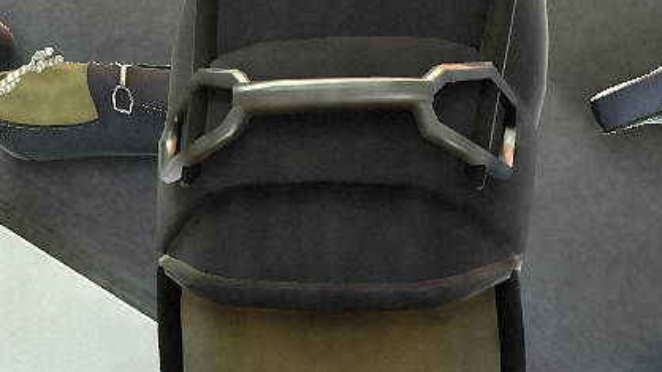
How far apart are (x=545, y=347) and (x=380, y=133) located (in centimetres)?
37.2

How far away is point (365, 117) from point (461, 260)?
21mm

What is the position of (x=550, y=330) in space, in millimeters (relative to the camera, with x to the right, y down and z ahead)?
(168, 111, 379)

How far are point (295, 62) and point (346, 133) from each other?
16 mm

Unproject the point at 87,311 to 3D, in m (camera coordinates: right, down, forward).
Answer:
(-0.177, 0.091, 0.348)

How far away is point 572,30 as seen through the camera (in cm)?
53.7

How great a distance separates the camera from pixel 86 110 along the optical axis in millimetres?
409

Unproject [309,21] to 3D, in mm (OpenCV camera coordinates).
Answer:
(-3, -26, 77)

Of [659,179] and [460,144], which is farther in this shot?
[659,179]

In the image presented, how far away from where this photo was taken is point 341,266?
5.1cm

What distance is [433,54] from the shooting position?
0.229 feet

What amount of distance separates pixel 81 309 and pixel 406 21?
35.3 centimetres

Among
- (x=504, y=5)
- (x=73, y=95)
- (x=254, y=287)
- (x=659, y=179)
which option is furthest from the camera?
(x=659, y=179)

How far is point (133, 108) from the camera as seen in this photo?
415 millimetres

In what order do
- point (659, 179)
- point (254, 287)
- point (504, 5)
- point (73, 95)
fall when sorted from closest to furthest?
point (254, 287), point (504, 5), point (73, 95), point (659, 179)

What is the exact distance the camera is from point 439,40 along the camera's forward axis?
0.236ft

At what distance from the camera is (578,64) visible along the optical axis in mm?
513

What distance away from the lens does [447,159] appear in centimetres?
6.1

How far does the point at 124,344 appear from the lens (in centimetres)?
33.6

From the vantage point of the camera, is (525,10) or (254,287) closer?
(254,287)

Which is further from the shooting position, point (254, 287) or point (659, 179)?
point (659, 179)

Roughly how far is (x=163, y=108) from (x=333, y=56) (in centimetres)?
38.8

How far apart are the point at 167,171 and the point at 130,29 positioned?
540mm
